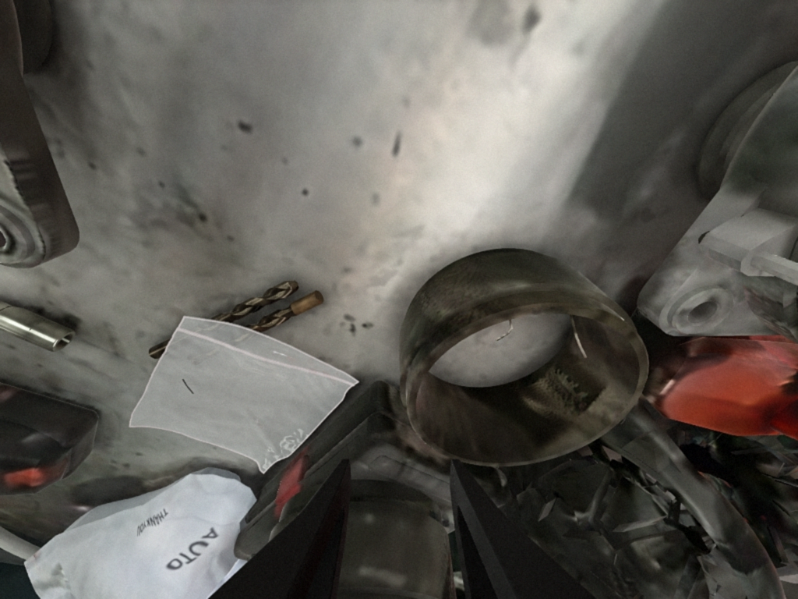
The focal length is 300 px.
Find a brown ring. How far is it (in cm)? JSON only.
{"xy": [601, 347], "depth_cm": 15.7}
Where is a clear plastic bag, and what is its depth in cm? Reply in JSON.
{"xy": [203, 358], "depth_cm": 18.1}
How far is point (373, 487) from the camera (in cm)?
18.5
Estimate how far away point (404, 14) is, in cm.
11.2
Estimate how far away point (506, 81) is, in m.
0.123
